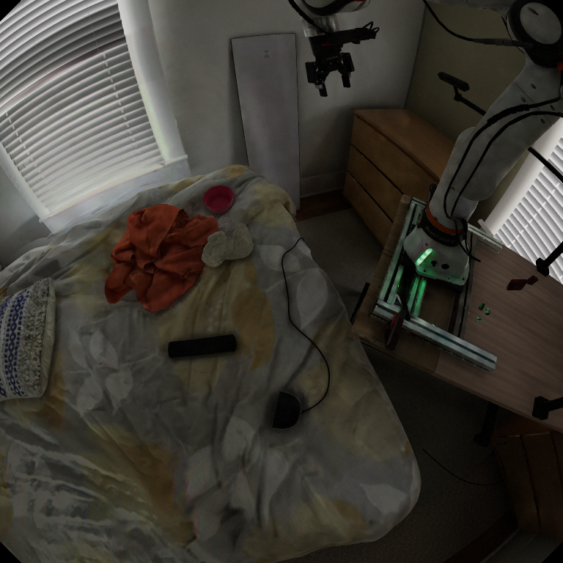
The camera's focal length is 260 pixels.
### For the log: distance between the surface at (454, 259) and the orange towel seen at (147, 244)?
95.0 cm

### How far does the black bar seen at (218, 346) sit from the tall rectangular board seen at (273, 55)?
139.9 cm

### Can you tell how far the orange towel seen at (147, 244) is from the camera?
82.6 cm

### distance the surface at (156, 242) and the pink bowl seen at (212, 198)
31.8 cm

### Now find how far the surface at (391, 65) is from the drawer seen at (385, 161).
73.7 cm

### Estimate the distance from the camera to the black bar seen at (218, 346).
70.4 cm

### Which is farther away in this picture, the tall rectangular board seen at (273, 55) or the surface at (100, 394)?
the tall rectangular board seen at (273, 55)

